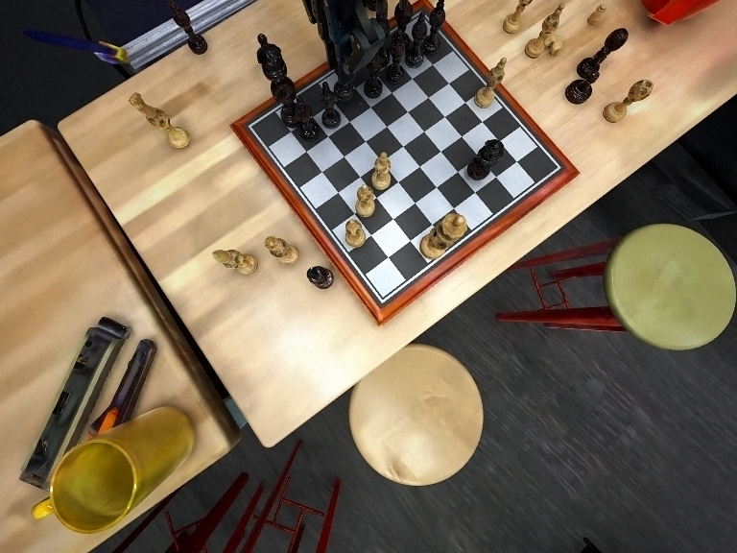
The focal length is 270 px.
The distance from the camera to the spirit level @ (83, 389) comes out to 36.1 cm.
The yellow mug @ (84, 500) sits 28.6 cm from the camera.
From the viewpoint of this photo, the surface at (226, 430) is 37.9 cm away.
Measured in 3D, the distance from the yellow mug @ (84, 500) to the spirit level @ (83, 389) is 14.0 cm.
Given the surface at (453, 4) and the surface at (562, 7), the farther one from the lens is the surface at (453, 4).
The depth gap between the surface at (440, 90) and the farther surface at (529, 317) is 69.1 cm.
